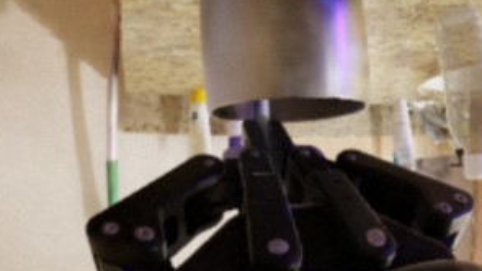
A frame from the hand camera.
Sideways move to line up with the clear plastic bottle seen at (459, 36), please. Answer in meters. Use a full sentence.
I need to move sideways to line up with the clear plastic bottle seen at (459, 36), and the move is 0.206 m to the right.
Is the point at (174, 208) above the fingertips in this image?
No.
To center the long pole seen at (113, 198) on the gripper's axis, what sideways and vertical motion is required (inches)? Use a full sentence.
It's 7.3 in to the left and 10.3 in down in the gripper's frame.
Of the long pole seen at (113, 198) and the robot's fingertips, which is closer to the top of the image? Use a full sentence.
The robot's fingertips are closer to the top edge than the long pole seen at (113, 198).
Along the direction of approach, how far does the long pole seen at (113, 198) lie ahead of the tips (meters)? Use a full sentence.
Along the tool axis, the long pole seen at (113, 198) sits beyond the tool tip by 0.301 m.
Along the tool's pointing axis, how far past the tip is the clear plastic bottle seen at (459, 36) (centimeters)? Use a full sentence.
The along-axis distance from the fingertips to the clear plastic bottle seen at (459, 36) works out to 8.0 cm.
